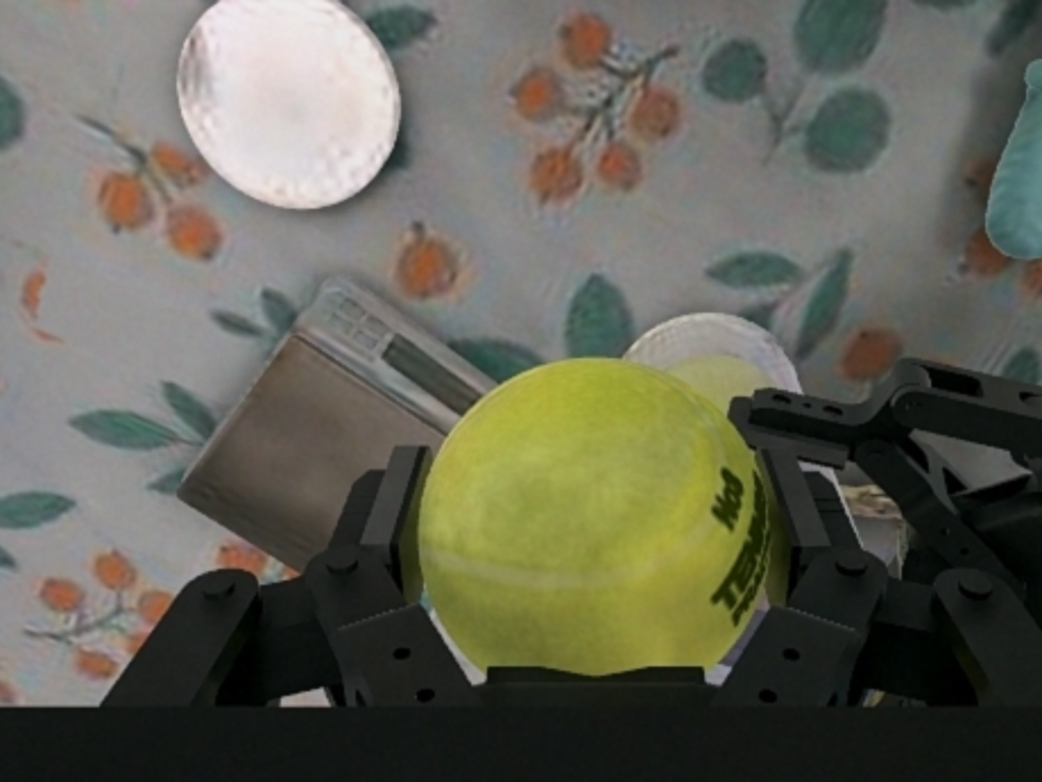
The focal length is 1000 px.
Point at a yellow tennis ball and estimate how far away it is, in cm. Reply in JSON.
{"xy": [624, 547], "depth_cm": 15.9}
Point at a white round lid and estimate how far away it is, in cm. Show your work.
Pixel: (306, 96)
Edge pixels: (178, 104), (400, 104)
Span in the image = 400 - 178 = 222 px
Actual span ~ 7.8 cm
Depth = focal length * actual span / span in the image = 1000 * 7.8 / 222 = 35.1 cm
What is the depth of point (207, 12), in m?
0.335
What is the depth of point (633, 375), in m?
0.178
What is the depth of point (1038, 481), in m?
0.296
